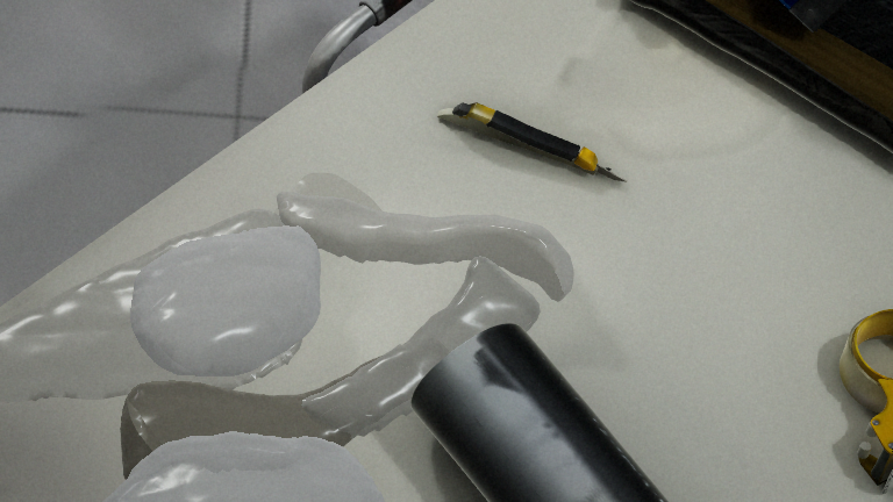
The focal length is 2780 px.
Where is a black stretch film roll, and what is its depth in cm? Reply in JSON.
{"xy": [480, 399], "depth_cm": 227.4}
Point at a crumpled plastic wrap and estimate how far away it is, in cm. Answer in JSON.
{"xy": [156, 338], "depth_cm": 229.9}
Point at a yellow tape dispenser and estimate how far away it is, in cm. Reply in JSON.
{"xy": [872, 323], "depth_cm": 241.6}
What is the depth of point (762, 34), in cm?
257.1
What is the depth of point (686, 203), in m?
2.518
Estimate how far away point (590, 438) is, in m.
2.255
